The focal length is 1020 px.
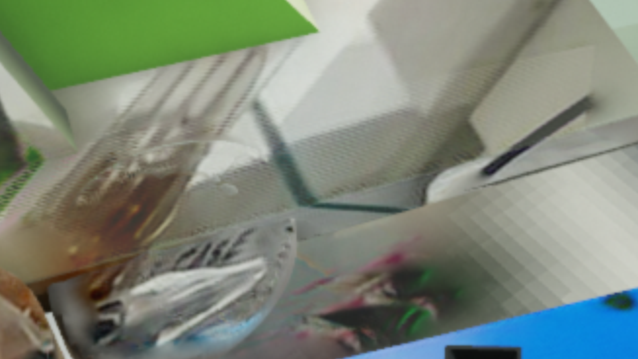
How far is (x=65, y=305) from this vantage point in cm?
39.7

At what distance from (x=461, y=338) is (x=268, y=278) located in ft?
0.264

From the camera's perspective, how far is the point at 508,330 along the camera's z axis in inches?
15.78

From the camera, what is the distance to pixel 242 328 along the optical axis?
401 millimetres

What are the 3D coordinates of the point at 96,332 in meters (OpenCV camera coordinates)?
(-0.082, 0.058, 0.391)

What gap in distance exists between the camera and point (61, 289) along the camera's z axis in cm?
40.1

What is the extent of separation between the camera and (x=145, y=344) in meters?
0.390

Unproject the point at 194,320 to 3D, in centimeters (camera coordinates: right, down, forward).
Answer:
(-4.7, 5.4, 39.5)

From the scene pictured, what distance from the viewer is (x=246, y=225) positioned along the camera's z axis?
0.417 metres

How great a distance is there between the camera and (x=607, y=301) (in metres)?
0.409

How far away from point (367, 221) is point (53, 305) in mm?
132

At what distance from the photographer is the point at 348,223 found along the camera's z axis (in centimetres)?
43.9

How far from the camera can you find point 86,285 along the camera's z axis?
15.76 inches

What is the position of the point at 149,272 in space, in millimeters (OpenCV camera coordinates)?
(-65, 36, 404)
